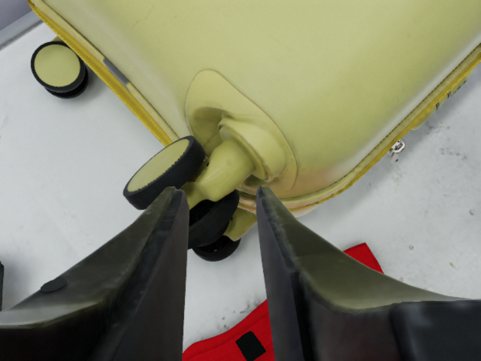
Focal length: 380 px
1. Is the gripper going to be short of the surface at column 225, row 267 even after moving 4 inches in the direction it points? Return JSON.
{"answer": false}
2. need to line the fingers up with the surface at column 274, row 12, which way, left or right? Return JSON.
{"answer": "right"}
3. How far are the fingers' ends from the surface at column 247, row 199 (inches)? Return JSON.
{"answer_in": 5.3}
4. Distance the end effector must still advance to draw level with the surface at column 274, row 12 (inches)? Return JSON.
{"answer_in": 4.5}
